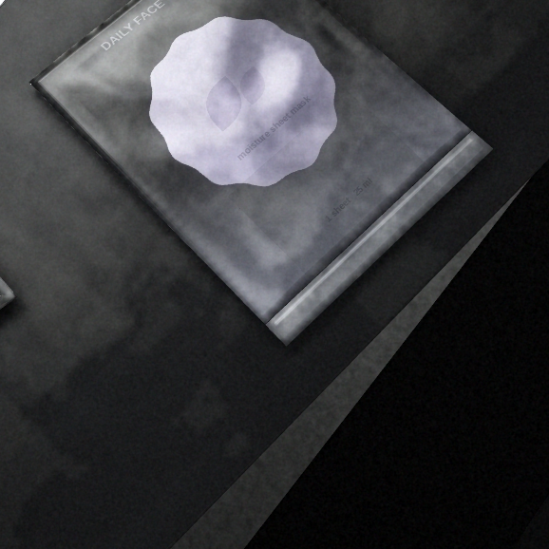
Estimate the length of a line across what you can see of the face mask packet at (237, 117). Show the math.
Physical size ≈ 13.3 cm
Edges: (148, 205), (341, 17)
Size in the image = √((341 - 148)² + (205 - 17)²) = 269 px
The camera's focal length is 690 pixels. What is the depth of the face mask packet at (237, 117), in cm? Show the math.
Distance = focal length · physical size / size in the image = 690 · 13.3 / 269 = 34.1 cm
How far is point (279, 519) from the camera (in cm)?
103.2
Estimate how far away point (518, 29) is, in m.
0.34
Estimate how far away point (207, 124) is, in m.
0.32
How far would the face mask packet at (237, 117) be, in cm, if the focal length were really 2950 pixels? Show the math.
Distance = focal length · physical size / size in the image = 2950 · 13.3 / 269 = 145.9 cm
